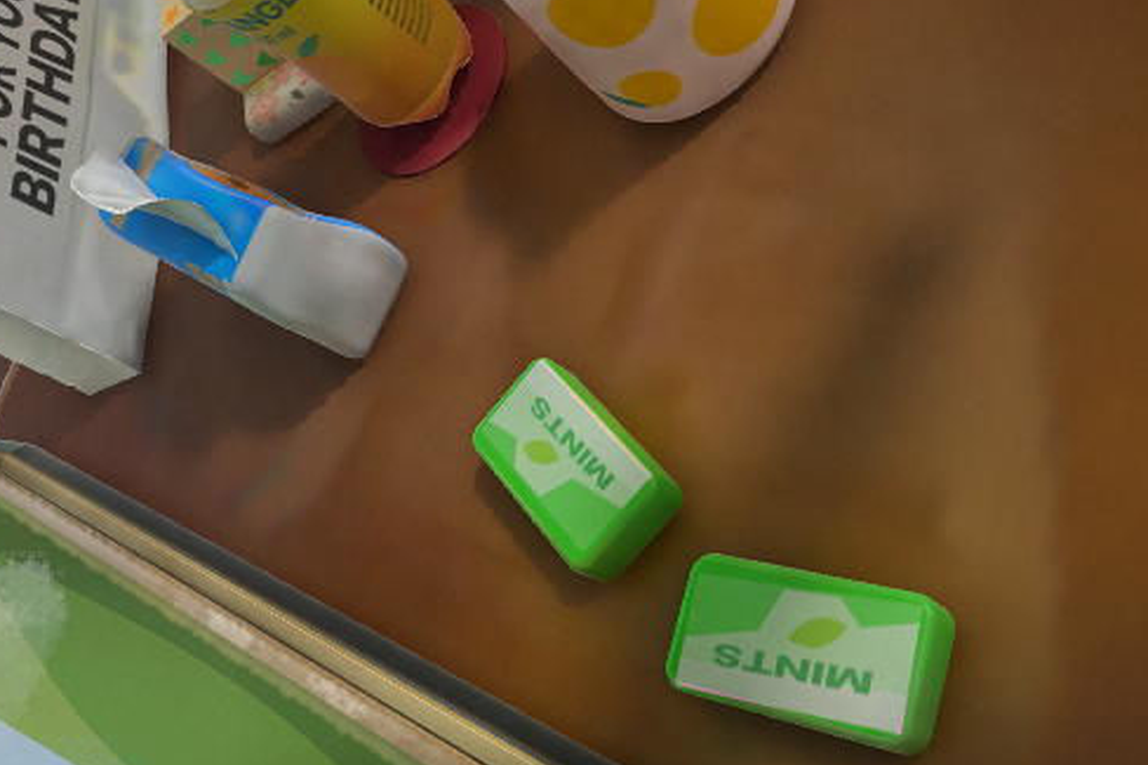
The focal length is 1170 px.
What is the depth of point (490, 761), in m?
0.39
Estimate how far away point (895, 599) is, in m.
0.34
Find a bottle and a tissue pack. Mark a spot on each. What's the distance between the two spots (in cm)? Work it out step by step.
Bottle: pixel (358, 3), depth ~ 49.1 cm
Tissue pack: pixel (309, 281), depth ~ 49.4 cm
Difference across the image ~ 11.8 cm
Depth difference = 49.4 - 49.1 = 0.3 cm
Distance = sqrt(difference across the image**2 + depth difference**2) = sqrt(11.8**2 + 0.3**2) = 11.8 cm
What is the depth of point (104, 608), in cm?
45.6
